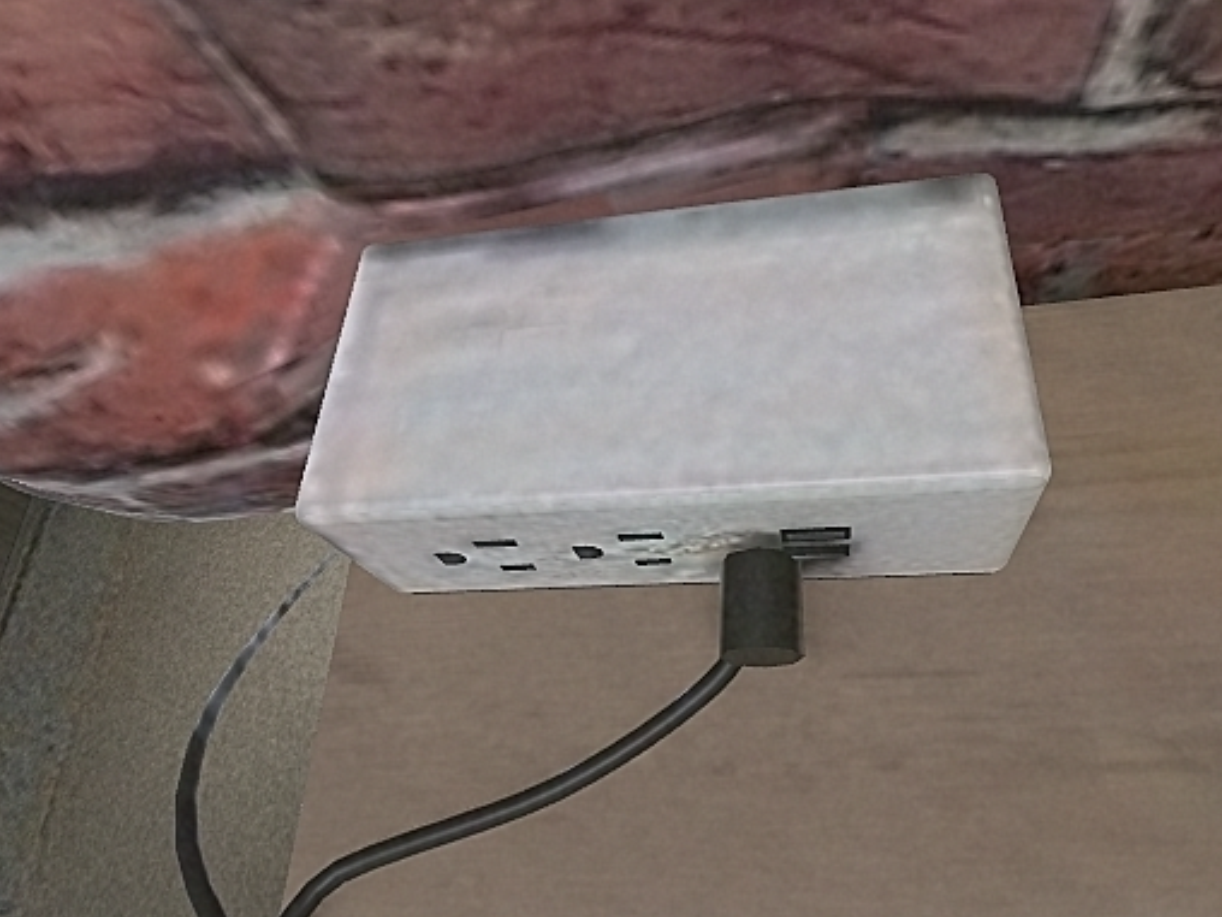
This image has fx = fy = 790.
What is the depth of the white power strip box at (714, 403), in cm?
14.9
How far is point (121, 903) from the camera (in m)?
1.07
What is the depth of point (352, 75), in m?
0.16
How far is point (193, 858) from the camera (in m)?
0.19
